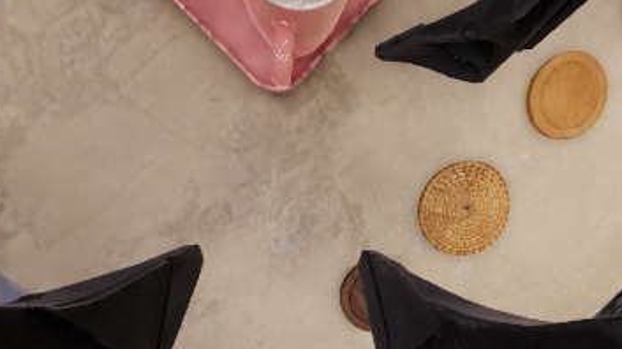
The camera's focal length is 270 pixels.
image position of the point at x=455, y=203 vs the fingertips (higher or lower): higher
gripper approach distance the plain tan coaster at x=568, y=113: 0.198 m
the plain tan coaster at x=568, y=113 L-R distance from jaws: 0.298 m right
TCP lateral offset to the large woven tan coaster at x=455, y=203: 0.176 m right
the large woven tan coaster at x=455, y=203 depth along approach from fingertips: 0.127 m
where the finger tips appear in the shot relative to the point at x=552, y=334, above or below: above
